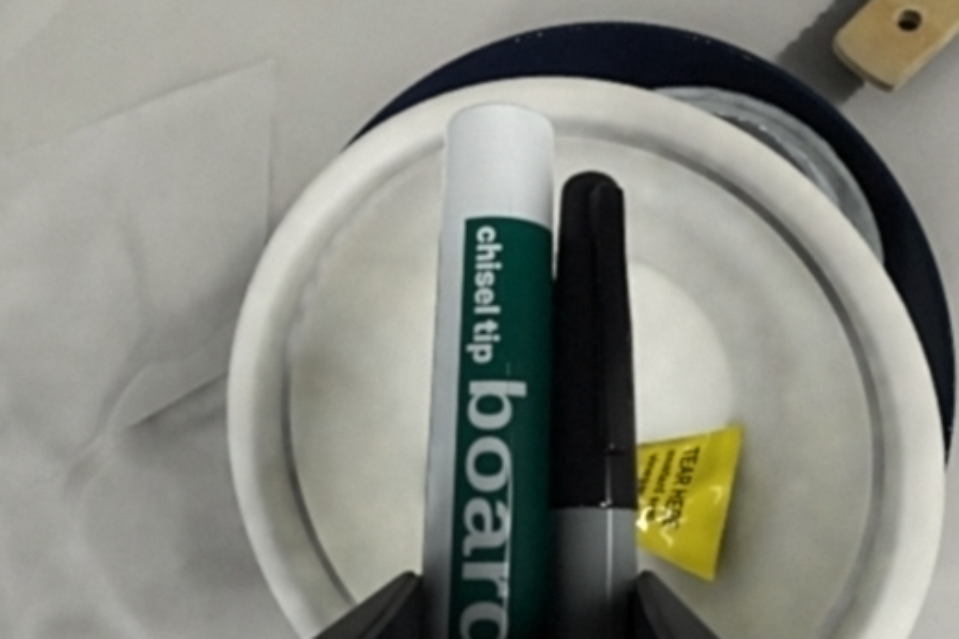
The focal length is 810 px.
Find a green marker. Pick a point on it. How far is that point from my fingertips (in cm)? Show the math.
Where the fingertips would meet: at (522, 596), depth ≈ 10.5 cm
Green marker: at (504, 443), depth ≈ 10.3 cm
Ahead = object depth - fingertip depth = 10.3 - 10.5 = -0.2 cm
Right of the fingertips ≈ -0.2 cm
Down from the fingertips ≈ -2.0 cm
Straight-line distance = sqrt(ahead^2 + right^2 + down^2) = sqrt((-0.2)^2 + (-0.2)^2 + (-2.0)^2) = 2.0 cm
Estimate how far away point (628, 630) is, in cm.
9.5
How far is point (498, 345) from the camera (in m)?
0.107
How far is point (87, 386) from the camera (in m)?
0.314
